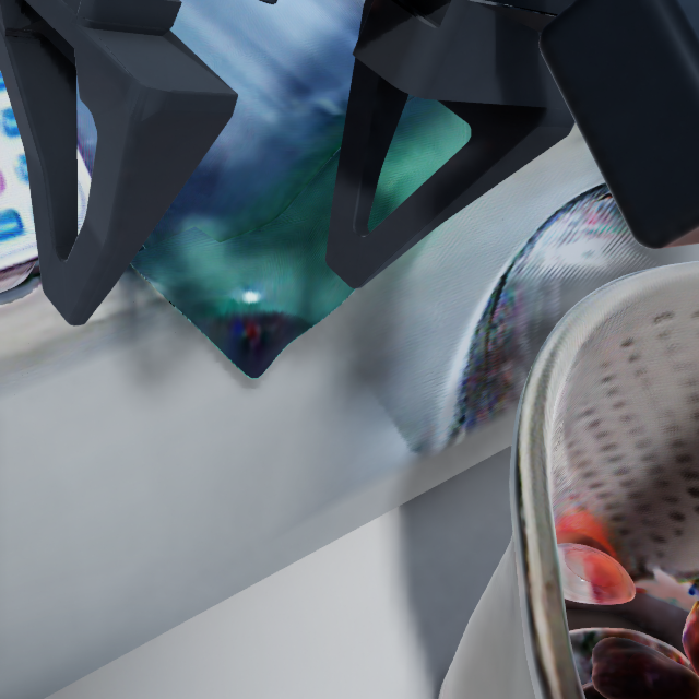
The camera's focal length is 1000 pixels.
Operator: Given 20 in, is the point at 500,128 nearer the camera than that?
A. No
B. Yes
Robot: B
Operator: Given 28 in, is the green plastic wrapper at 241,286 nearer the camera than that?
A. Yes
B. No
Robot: A
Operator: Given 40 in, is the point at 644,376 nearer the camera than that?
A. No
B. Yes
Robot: B
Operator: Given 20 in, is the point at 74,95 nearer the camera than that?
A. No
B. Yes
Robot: B
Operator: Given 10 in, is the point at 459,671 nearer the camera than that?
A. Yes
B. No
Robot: B
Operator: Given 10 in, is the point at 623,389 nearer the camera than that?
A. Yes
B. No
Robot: B
